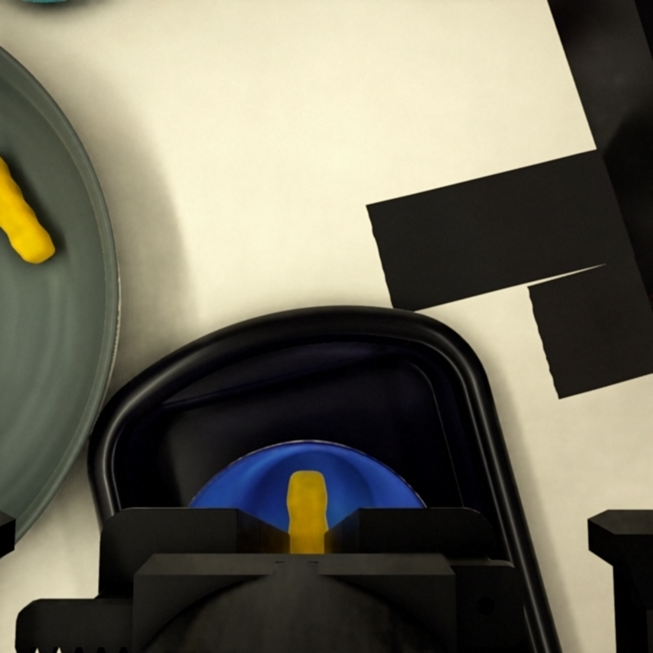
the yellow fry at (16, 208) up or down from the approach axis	up
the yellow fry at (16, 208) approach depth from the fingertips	3.2 cm
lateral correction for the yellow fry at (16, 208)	left
